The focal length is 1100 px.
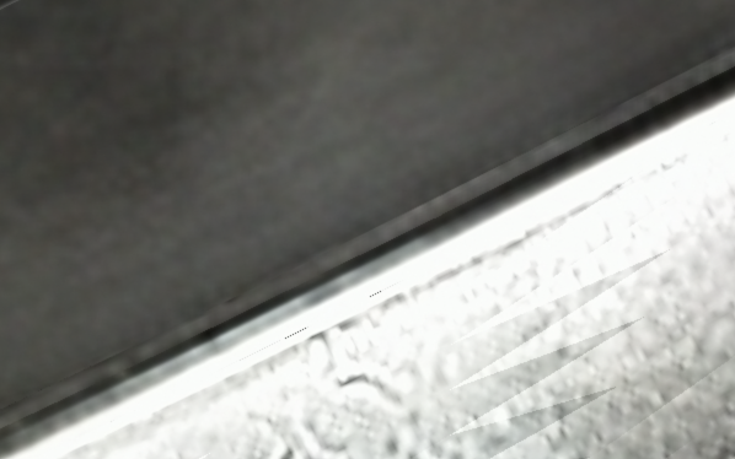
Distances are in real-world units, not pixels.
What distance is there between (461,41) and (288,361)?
3.44 inches

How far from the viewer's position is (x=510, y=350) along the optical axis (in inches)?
8.37

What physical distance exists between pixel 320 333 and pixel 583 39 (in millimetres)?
79

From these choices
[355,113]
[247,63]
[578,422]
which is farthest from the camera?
[578,422]

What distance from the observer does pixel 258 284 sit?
20.6 centimetres

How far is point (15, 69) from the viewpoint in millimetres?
103

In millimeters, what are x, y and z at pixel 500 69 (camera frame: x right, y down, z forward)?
(20, -24, 164)

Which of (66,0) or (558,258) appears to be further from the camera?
(558,258)

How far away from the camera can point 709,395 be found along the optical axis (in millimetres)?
210

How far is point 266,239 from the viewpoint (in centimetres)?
18.4

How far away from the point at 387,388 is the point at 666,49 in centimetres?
8.2

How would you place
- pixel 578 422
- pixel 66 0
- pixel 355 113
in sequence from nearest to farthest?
pixel 66 0 → pixel 355 113 → pixel 578 422

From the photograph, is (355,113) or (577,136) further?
(577,136)

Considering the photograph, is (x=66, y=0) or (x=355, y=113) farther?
(x=355, y=113)

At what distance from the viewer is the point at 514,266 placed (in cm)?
21.4

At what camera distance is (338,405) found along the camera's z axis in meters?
0.212

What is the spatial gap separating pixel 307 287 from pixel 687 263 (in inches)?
2.95

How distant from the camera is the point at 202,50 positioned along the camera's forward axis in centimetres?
11.7

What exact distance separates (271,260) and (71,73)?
9.1cm

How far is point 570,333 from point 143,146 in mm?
110

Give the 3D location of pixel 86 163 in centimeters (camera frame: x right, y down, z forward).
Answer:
(-3.2, -0.8, 12.8)

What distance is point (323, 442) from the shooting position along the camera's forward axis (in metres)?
0.211

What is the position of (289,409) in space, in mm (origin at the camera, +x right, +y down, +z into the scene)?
(-15, 35, 212)
